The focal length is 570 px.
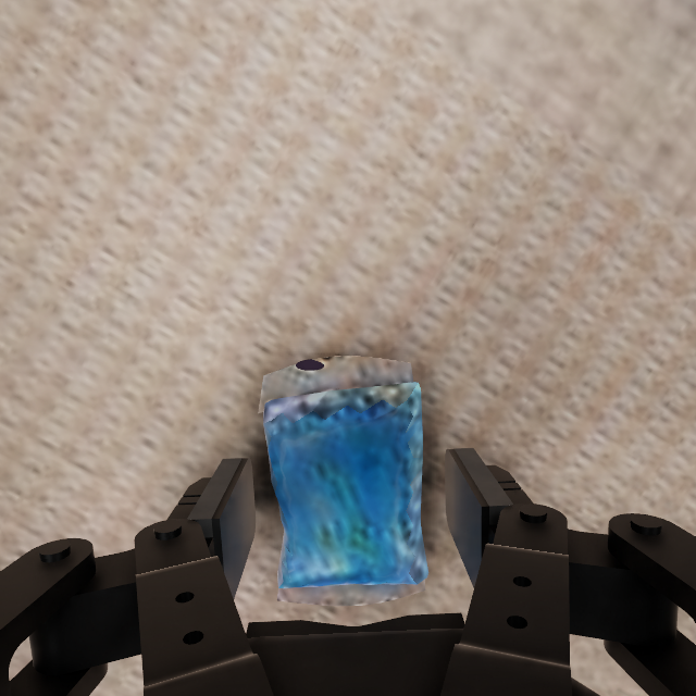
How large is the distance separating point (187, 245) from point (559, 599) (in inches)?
4.61

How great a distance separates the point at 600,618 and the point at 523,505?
0.073 ft

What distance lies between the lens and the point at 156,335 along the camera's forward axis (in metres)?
0.15

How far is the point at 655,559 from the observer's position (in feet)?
0.30

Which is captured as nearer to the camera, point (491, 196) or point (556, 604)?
point (556, 604)

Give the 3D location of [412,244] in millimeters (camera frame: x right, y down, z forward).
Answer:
(17, -27, 148)

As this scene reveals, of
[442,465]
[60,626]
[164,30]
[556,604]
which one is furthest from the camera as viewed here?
[442,465]

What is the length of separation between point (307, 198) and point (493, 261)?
2.00 inches

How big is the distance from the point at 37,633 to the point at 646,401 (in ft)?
0.49

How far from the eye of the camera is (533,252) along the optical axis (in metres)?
0.15

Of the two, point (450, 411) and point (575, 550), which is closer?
point (575, 550)

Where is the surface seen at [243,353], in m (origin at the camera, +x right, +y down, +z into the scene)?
(-0.028, 0.002, 0.153)

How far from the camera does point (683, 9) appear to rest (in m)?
0.14

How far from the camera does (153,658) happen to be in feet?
0.22

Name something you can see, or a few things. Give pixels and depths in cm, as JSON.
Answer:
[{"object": "blue packet", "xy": [344, 471], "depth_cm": 14.2}]

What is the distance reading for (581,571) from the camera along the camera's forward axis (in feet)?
0.33

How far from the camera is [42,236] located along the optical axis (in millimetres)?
147

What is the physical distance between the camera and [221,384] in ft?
0.51
